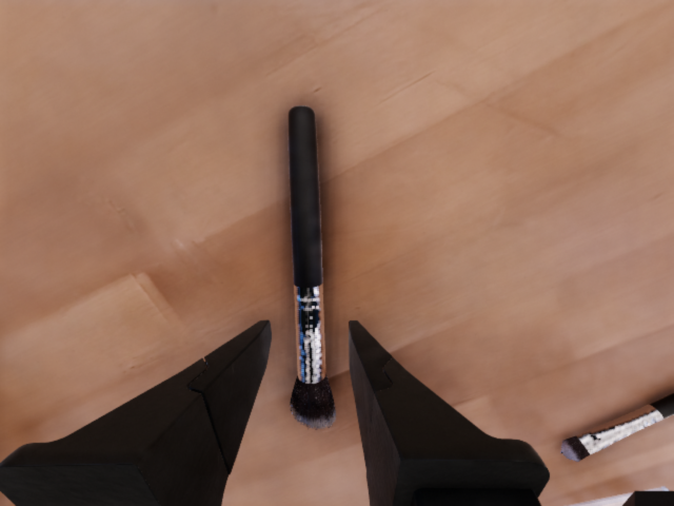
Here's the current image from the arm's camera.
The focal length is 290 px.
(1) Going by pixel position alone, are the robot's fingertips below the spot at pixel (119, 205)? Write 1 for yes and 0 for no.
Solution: 1.
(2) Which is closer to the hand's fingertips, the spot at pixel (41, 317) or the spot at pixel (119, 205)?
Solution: Closest is the spot at pixel (119, 205).
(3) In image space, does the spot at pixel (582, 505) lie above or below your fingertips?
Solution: In the image, the spot at pixel (582, 505) is below the fingertips.
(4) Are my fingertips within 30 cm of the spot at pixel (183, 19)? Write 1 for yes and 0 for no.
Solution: 1
